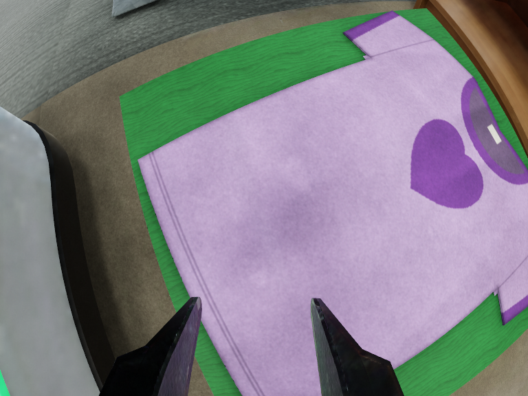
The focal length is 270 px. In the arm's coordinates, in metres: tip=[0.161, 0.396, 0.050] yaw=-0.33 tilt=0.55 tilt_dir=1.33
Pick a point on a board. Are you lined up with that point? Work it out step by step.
Board: at (238, 86)
Going straight down, the gripper lands at: (269, 274)
Gap right in the image ≈ -0.033 m
Gap up in the image ≈ 0.188 m
Image right, in the arm's axes = (cos(yaw), sin(yaw)) = (cos(-0.33), sin(-0.33)) = (0.946, -0.324)
Image up, in the arm's axes = (-sin(yaw), cos(yaw)) = (0.324, 0.946)
Move = gap right × image right + gap up × image up = -0.033 × (0.946, -0.324) + 0.188 × (0.324, 0.946) = (0.030, 0.189) m
Goal = tip + move = (0.161, 0.396) + (0.030, 0.189) = (0.191, 0.585) m
Length of the move = √(0.030² + 0.189²) = 0.191 m
Lined up (within 0.02 m)? 0.191 ≥ 0.02, so no
